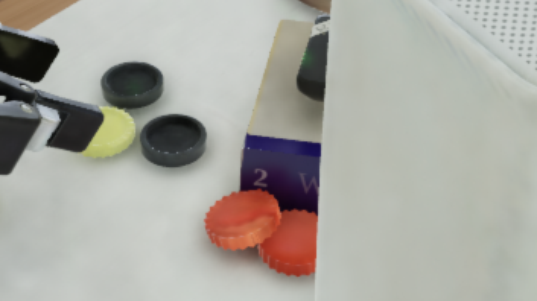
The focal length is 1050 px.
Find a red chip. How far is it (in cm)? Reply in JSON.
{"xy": [257, 210], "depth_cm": 44.7}
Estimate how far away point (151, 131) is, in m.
0.502
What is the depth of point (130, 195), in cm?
47.2
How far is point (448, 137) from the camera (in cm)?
26.0
